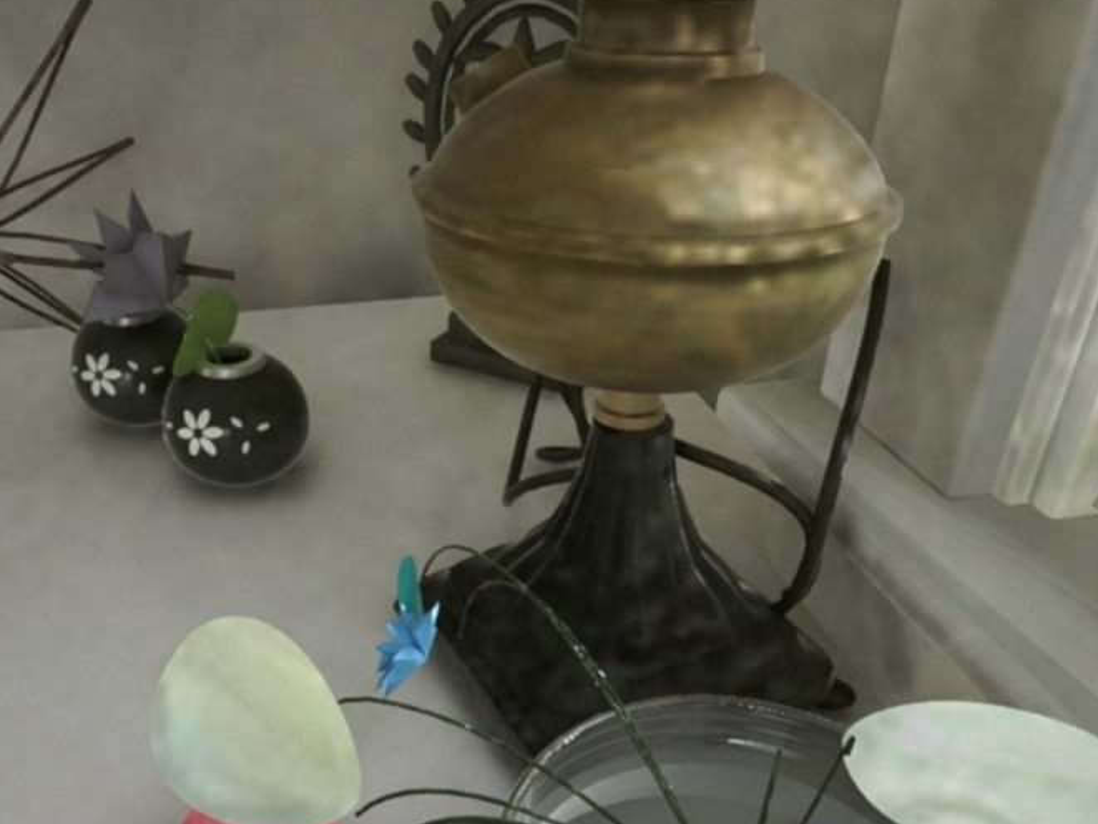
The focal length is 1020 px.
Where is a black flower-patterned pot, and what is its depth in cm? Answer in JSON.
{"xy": [236, 401], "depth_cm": 45.4}
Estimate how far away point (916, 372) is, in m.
0.344
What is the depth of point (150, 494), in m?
0.480
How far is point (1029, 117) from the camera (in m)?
0.282
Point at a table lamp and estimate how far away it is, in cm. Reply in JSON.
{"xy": [663, 138], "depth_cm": 23.9}
